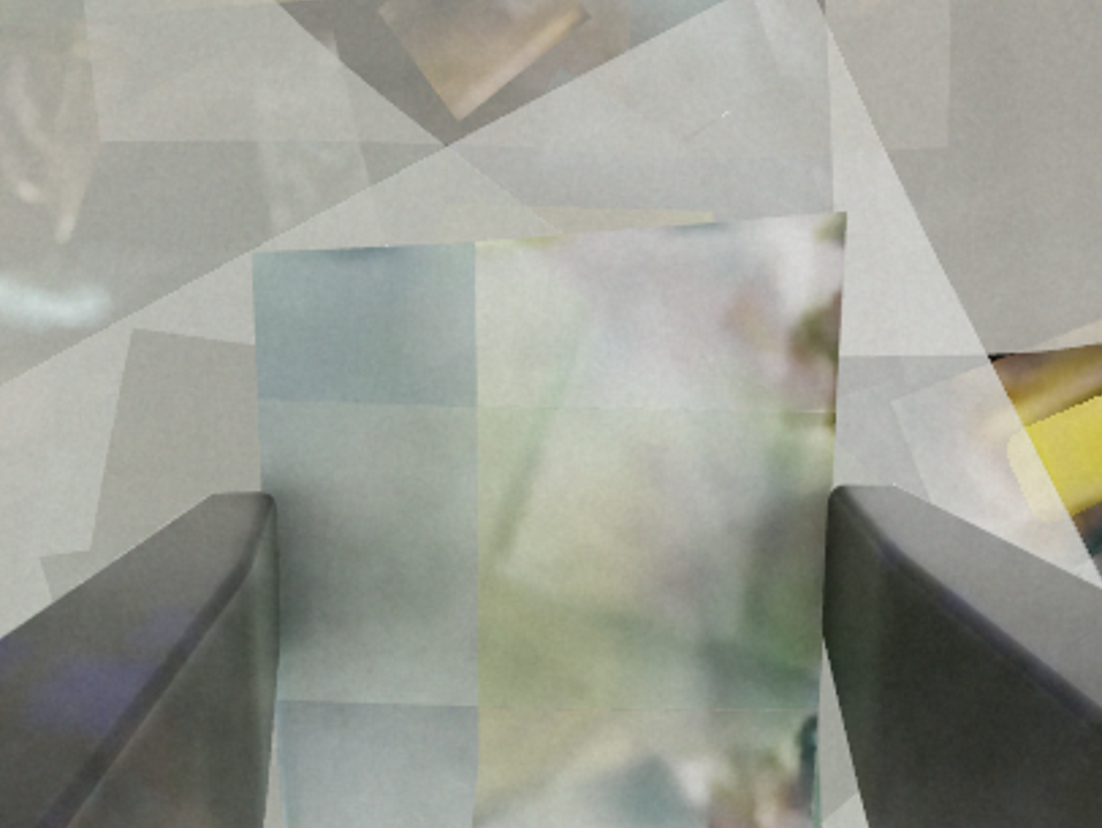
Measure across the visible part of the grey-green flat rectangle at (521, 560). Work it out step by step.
True size ≈ 3.5 cm
Opposite edges: (279, 571), (824, 548)
Size in pixels = √((824 − 279)² + (571 − 548)²) = 545 px
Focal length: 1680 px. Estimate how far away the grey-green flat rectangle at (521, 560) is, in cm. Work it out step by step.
Depth = focal length × true size / size in pixels = 1680 × 3.5 / 545 = 10.8 cm
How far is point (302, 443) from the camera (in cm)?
10.6
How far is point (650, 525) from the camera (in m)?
0.108
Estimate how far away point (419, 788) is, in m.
0.112
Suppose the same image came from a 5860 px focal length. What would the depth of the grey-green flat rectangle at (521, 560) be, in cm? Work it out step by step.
Depth = focal length × true size / size in pixels = 5860 × 3.5 / 545 = 37.6 cm
